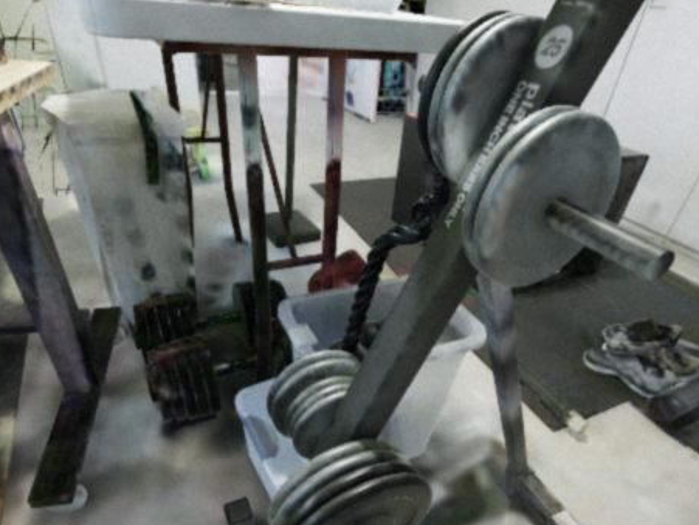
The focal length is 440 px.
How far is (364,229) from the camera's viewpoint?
214.3 cm

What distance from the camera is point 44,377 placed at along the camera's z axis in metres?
1.18

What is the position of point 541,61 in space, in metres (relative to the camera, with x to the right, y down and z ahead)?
(0.175, -0.175, 0.433)

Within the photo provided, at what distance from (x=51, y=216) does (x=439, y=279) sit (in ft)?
6.92

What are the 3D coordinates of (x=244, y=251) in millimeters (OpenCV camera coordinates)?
(-436, -21, 1885)

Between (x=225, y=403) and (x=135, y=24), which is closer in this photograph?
(x=135, y=24)

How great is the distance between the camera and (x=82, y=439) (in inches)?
34.87

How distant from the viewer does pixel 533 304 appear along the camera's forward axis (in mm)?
1674

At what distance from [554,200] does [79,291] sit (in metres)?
1.60

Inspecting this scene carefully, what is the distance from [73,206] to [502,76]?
2.20 meters

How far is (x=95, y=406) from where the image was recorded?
3.217ft

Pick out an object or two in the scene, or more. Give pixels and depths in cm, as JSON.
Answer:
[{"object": "training shoe", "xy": [620, 330], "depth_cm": 147.2}, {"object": "weight rack", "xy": [439, 281], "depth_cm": 47.6}, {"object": "barbell plate", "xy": [589, 155], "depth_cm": 40.0}]

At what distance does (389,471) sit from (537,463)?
0.72m

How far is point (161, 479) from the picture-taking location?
92.4cm

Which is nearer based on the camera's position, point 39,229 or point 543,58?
point 543,58

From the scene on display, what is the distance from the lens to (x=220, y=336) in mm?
1381

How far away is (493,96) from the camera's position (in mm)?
458
